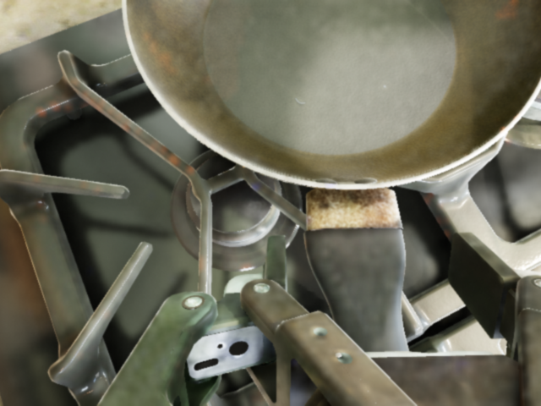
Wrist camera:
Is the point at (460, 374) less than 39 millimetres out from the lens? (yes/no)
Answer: no
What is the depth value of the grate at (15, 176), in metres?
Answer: about 0.217 metres
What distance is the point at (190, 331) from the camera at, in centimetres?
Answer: about 10.4 centimetres
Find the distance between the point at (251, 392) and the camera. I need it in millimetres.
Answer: about 214 millimetres
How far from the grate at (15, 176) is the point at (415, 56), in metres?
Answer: about 0.219 metres
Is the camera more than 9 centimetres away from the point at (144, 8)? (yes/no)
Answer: yes
